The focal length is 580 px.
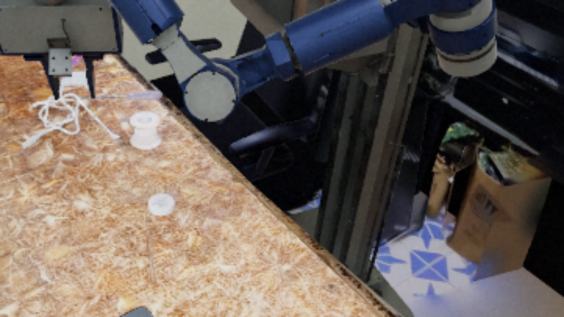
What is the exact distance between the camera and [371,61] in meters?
1.142

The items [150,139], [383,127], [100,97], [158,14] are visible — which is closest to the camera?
[158,14]

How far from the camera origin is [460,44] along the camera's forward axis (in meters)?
0.718

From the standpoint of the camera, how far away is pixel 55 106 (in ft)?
3.389

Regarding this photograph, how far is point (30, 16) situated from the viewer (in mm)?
689

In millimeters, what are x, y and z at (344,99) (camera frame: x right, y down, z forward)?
(143, -136, 1344)

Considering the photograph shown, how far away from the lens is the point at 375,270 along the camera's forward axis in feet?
5.507

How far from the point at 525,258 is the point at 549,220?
0.685 ft

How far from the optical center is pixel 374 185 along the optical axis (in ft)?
4.721

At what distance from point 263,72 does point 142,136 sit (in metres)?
0.334

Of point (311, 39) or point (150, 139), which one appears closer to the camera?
point (311, 39)

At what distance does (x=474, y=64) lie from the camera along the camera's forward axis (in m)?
0.748

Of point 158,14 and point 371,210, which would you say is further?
point 371,210

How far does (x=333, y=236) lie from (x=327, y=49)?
36.87 inches

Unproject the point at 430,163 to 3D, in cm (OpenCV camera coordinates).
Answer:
(61.7, 1.9, 245.6)

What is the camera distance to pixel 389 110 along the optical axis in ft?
4.099

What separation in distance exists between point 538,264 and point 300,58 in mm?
1852
